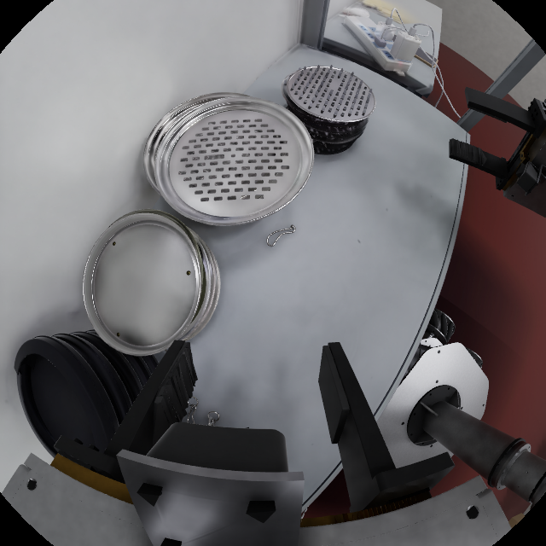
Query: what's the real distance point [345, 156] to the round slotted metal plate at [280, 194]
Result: approximately 17.8 cm
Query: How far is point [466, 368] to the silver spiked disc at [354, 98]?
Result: approximately 93.9 cm
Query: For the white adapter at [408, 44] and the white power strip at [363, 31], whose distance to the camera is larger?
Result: the white power strip
